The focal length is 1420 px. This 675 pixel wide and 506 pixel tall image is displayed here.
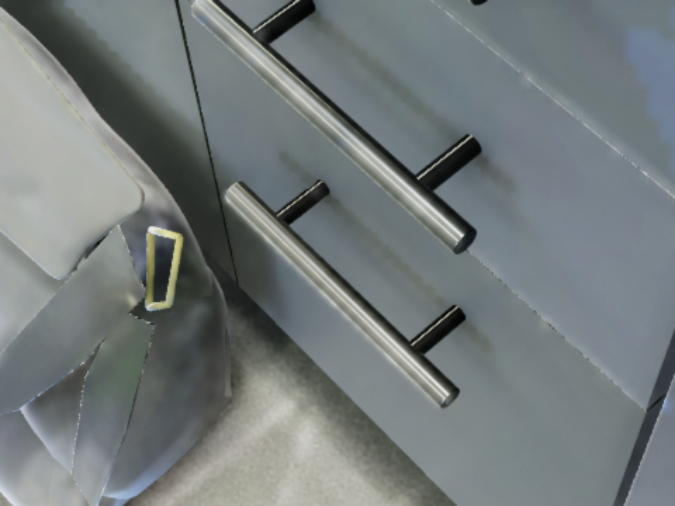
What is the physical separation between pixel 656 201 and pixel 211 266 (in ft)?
2.10

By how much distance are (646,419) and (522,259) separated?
83 millimetres

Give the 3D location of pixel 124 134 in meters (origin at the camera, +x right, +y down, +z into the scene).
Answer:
(-0.141, -0.078, 0.933)

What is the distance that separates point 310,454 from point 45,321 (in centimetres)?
25.3

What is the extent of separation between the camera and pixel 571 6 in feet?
1.40

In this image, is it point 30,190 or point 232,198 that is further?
point 30,190

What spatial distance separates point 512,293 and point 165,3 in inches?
9.52

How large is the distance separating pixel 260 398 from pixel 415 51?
0.52 metres

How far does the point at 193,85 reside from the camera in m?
0.76

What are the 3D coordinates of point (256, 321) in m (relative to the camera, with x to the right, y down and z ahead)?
(-0.059, 0.050, 1.040)

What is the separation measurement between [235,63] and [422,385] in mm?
182

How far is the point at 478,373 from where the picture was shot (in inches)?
27.08

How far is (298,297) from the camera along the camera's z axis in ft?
2.79

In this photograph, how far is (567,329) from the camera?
1.881 ft

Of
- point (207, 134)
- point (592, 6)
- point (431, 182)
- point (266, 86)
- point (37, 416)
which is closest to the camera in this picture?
point (592, 6)

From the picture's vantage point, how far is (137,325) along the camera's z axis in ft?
2.49

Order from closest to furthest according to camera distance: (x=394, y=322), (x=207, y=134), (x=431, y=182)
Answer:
1. (x=431, y=182)
2. (x=394, y=322)
3. (x=207, y=134)

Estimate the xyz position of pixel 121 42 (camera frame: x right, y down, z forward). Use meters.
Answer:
(-0.124, -0.120, 0.810)

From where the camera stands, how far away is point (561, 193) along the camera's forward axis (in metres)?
0.51

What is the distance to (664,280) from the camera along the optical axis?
0.48 m

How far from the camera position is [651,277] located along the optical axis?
49.1cm

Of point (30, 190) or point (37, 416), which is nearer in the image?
point (30, 190)

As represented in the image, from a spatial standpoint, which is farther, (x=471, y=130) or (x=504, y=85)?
(x=471, y=130)
